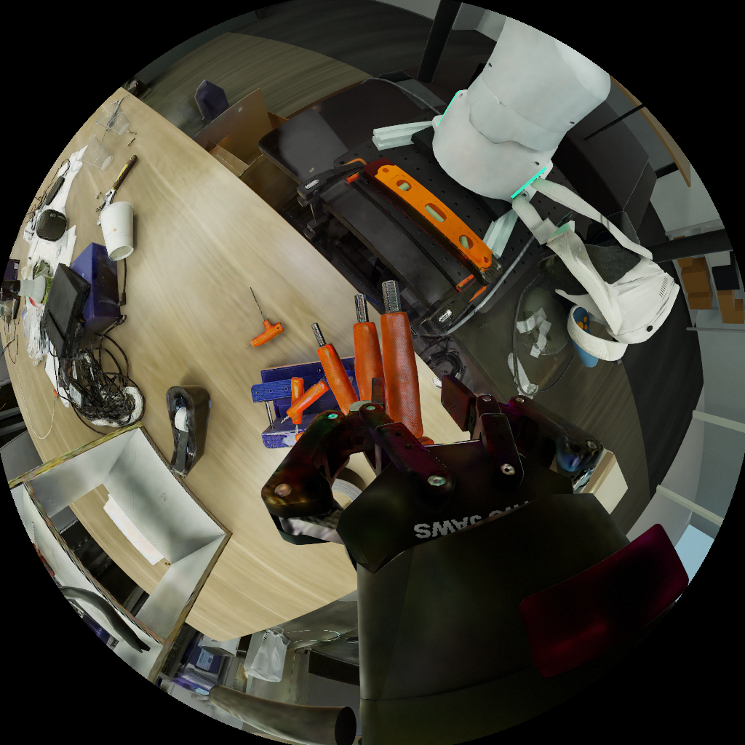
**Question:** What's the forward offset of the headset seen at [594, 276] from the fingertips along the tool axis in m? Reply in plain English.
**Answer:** Around 0.037 meters forward.

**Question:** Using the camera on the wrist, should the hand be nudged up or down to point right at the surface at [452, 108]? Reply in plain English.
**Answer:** Looks like up.

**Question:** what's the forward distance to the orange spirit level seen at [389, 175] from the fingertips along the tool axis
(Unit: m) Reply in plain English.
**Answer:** 0.193 meters more.

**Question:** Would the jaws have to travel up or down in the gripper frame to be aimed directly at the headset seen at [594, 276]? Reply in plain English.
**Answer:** It's up in the gripper's frame.

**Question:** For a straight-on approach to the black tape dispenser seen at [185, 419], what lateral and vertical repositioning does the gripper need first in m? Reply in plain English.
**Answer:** 0.321 meters left and 0.126 meters down.

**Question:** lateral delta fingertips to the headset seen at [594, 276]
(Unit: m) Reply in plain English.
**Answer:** Maybe 0.194 meters right.

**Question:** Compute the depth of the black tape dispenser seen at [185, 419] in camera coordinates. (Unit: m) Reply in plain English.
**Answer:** About 0.344 meters from the camera.

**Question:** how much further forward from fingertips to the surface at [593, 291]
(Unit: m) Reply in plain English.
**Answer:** I'd say 0.040 meters.

